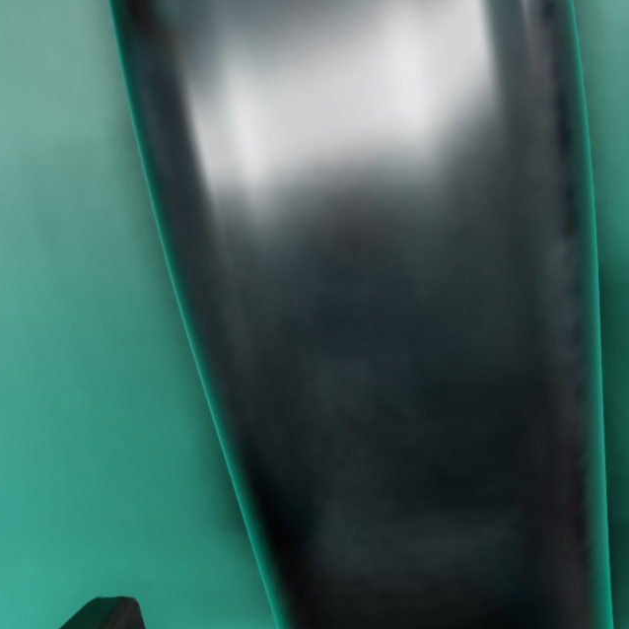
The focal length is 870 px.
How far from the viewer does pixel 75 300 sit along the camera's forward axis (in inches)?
4.05

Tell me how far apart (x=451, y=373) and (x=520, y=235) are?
15mm

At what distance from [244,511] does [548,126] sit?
0.054 m

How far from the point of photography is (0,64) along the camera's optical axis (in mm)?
88

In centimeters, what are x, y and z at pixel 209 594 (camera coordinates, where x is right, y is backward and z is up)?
(-1.4, -12.9, -3.8)

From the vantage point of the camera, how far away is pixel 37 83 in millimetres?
88

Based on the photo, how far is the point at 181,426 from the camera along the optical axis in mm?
112

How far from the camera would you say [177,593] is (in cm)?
12.9

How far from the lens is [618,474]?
0.107 metres

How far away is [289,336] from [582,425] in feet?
0.101

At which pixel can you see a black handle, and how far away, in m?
(368, 269), 0.076 m

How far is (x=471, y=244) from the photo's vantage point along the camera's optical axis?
74 millimetres

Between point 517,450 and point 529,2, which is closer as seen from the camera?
point 529,2

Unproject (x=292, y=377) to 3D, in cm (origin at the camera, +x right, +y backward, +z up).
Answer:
(-0.2, -8.4, -0.6)

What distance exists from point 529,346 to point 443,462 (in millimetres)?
15

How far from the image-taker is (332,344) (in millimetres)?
81
